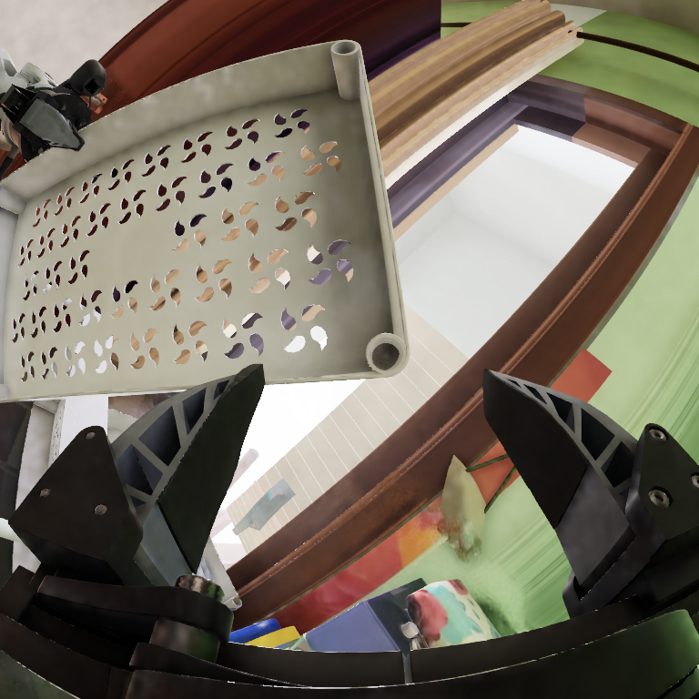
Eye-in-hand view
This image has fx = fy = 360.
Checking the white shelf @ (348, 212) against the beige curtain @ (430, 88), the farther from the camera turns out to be the beige curtain.
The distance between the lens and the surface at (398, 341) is fourteen centimetres.
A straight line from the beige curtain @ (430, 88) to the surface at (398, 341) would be sixty-five centimetres long.
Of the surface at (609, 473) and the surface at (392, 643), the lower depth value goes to the surface at (609, 473).
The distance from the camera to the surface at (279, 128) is twenty centimetres.
